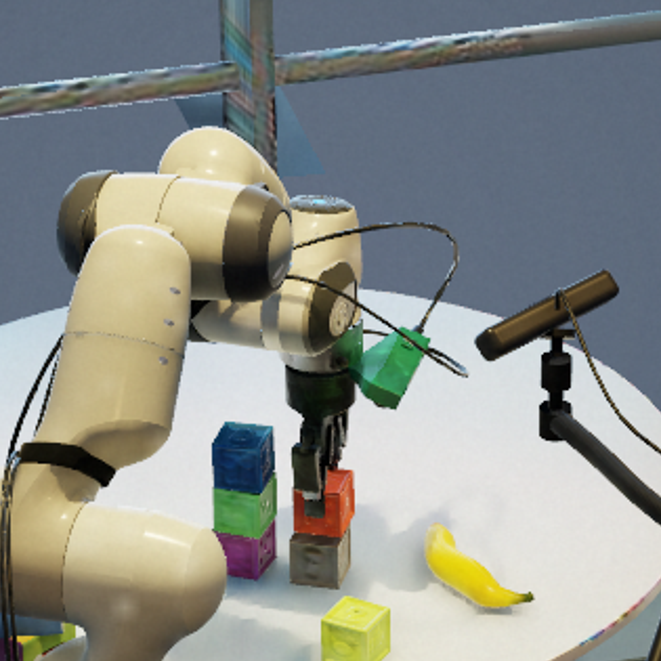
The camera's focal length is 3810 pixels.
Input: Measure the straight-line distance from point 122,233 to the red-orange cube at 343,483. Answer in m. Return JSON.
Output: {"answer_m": 0.74}
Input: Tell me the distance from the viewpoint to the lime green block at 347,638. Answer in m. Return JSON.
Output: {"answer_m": 3.91}
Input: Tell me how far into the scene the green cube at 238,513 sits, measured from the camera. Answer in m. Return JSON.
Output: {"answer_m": 4.06}
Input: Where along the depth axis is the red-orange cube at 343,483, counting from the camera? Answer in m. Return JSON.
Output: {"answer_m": 4.03}
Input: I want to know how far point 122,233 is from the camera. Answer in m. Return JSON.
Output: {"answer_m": 3.36}
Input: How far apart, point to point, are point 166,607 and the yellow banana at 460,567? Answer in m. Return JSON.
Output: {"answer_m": 0.81}
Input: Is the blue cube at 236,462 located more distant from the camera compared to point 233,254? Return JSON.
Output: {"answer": true}
